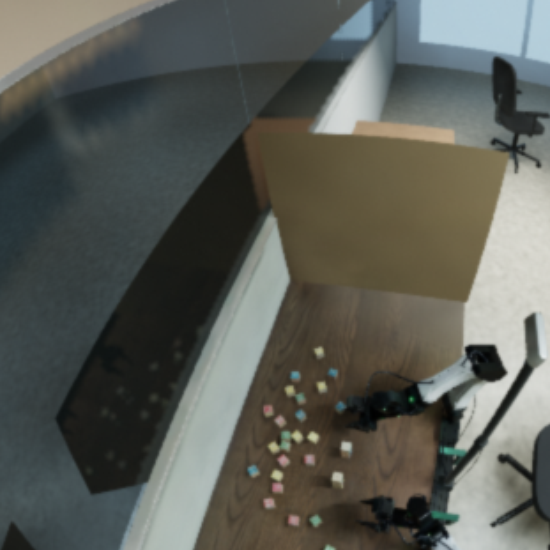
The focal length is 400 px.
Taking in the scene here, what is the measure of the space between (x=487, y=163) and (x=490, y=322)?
1598 mm

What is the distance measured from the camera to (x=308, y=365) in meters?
1.546

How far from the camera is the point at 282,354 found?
5.255ft

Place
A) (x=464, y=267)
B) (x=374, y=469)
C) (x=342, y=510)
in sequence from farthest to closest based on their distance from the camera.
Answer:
1. (x=464, y=267)
2. (x=374, y=469)
3. (x=342, y=510)

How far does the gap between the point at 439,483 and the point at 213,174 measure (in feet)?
3.952

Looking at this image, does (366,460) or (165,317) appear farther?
(366,460)

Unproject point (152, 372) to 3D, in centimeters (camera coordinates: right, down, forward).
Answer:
(-31.0, 23.6, 95.6)

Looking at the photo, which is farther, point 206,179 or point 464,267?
point 464,267

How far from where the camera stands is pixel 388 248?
1531mm

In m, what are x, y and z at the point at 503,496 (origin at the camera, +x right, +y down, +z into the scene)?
(1.176, 1.126, 1.608)

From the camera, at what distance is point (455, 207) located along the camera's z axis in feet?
4.209

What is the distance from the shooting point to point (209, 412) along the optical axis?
1201 millimetres

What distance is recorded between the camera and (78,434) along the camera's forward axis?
0.702 metres

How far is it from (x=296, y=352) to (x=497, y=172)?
3.351 ft

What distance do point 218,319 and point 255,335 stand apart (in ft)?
0.936

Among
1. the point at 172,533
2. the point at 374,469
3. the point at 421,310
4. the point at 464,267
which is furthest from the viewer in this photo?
the point at 421,310

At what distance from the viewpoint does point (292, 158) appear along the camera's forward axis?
1355mm

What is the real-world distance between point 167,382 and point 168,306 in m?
0.205

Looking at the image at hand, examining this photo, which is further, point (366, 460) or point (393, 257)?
point (393, 257)

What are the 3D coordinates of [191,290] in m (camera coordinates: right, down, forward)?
(-0.233, 0.042, 1.110)

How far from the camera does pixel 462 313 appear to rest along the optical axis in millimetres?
1587

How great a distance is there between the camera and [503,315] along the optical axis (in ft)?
7.806

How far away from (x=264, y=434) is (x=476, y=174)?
1165 mm
